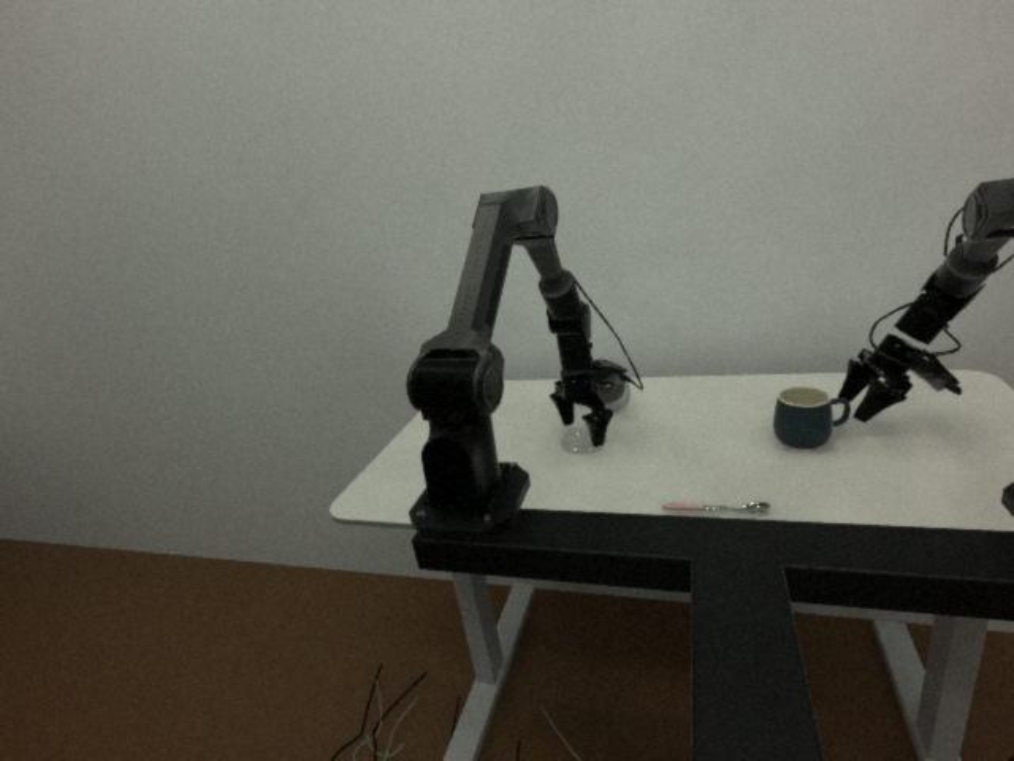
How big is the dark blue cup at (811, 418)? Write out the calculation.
True size ~ 11.8 cm
Opposite edges: (774, 412), (839, 424)
Size in the image = sqrt((839 - 774)**2 + (424 - 412)**2) = 66 px
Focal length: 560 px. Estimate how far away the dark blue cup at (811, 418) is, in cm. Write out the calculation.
Depth = focal length * true size / size in the image = 560 * 11.8 / 66 = 100.1 cm
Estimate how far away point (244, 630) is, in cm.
183.1
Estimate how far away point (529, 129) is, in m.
1.250
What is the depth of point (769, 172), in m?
1.153
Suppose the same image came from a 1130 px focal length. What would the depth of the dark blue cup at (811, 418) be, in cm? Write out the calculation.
Depth = focal length * true size / size in the image = 1130 * 11.8 / 66 = 202.0 cm
